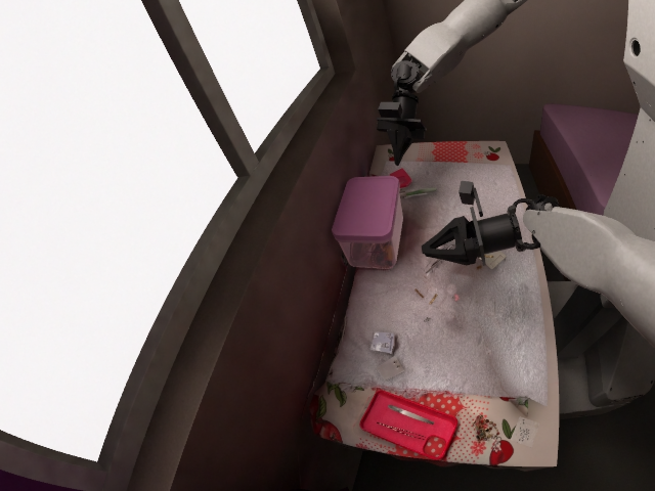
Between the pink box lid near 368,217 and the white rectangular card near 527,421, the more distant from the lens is the pink box lid.
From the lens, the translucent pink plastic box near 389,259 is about 603 mm away.
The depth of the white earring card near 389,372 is 488 mm.
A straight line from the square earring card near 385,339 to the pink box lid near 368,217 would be 233 mm long.
